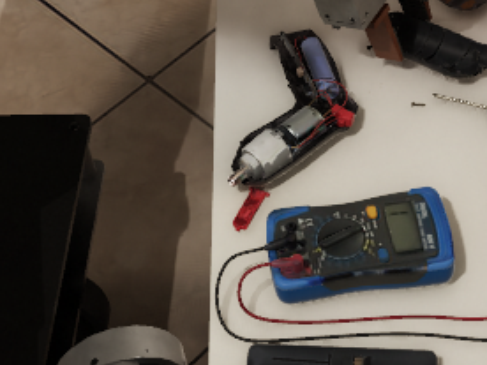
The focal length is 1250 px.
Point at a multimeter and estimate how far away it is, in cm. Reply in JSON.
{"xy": [374, 233], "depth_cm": 99.1}
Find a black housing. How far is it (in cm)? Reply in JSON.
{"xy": [427, 36], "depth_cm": 115.8}
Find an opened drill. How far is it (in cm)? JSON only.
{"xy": [313, 97], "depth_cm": 112.9}
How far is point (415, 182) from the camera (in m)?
1.063
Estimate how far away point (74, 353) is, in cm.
50.9
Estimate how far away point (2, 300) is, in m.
1.315
